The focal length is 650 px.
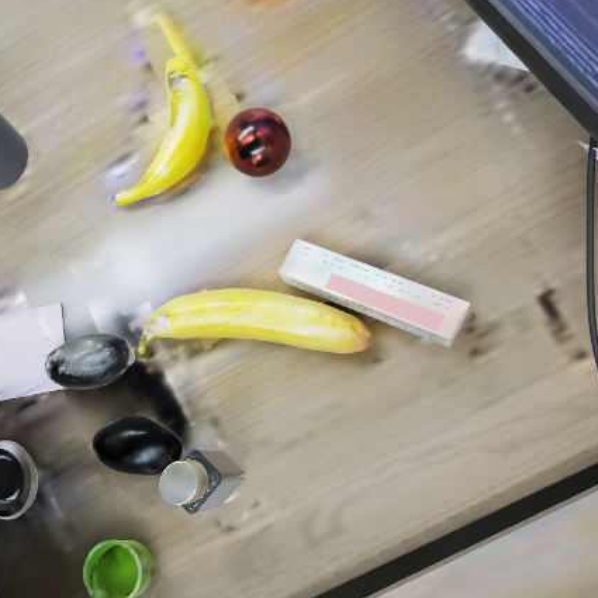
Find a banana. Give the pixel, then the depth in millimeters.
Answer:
(180, 148), 568 millimeters

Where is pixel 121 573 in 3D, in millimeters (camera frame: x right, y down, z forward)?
(-142, 221, 501)

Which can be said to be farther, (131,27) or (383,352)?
(131,27)

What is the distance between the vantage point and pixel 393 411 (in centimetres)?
50.9

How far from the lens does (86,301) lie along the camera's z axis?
0.574m

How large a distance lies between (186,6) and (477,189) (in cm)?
32.7

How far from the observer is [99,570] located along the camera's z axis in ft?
1.625

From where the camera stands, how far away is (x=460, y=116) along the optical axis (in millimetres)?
565

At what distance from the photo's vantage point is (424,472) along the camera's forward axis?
494 millimetres

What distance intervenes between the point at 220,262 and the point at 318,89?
0.575ft

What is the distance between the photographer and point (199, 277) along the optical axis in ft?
1.848

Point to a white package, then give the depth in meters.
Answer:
(314, 262), 0.521 meters

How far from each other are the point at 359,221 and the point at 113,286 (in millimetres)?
221

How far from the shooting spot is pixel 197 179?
0.589m

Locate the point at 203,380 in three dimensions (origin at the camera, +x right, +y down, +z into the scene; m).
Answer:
(-0.080, 0.068, 0.538)

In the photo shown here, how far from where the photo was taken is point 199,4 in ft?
2.089

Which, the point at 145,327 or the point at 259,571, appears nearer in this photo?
the point at 259,571

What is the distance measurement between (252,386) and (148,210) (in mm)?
189
